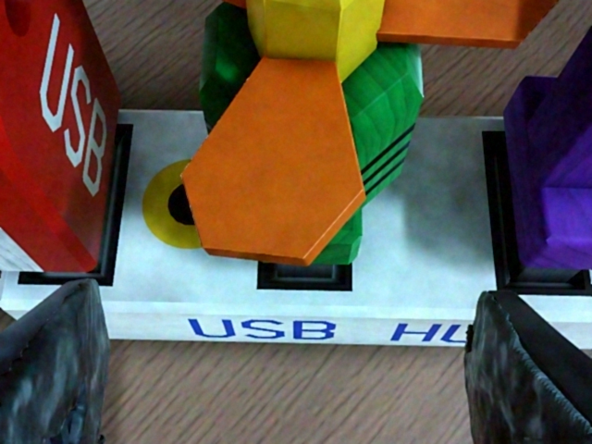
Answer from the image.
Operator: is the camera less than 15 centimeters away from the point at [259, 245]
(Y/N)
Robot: Y
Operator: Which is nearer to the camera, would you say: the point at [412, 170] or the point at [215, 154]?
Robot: the point at [215, 154]
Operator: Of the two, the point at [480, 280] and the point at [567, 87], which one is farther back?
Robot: the point at [480, 280]
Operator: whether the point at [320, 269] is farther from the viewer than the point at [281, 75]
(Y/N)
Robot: Y
